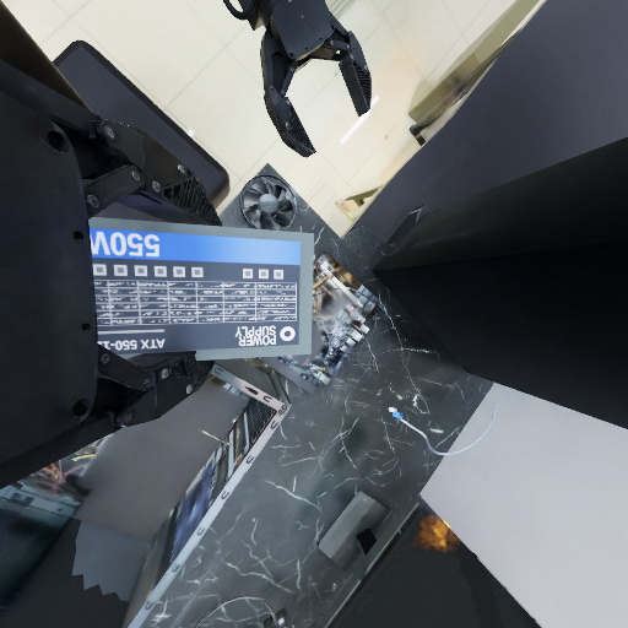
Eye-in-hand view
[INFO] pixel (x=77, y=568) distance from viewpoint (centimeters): 38.6
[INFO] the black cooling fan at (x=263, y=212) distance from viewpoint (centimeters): 42.9
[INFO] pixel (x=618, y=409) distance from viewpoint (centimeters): 39.0
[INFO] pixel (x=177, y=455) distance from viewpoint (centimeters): 48.1
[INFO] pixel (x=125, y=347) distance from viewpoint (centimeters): 13.4
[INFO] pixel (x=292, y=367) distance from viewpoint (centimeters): 53.3
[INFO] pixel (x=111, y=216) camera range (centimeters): 86.4
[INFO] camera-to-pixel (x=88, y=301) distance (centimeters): 6.8
